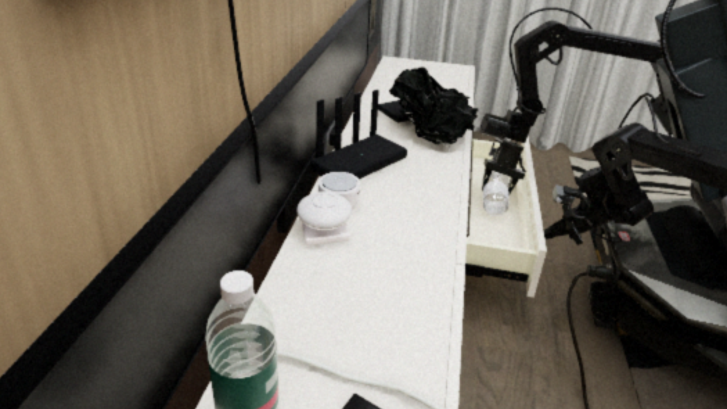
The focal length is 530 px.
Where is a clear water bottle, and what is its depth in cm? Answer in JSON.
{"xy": [233, 369], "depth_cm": 50.6}
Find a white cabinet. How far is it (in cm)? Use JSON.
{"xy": [453, 405], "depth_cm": 66.0}
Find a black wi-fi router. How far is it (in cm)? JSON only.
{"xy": [382, 149], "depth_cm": 118.1}
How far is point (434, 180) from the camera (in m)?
1.12
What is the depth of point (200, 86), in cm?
69.0
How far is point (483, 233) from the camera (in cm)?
138.5
